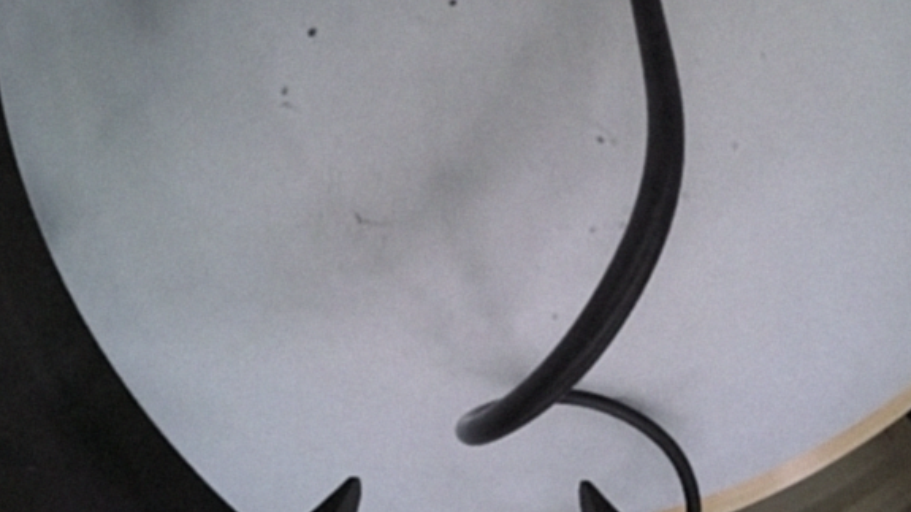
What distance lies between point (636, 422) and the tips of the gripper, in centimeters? 10.3 cm
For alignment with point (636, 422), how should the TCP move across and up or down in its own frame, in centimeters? right: 7.0 cm / down: 3.1 cm
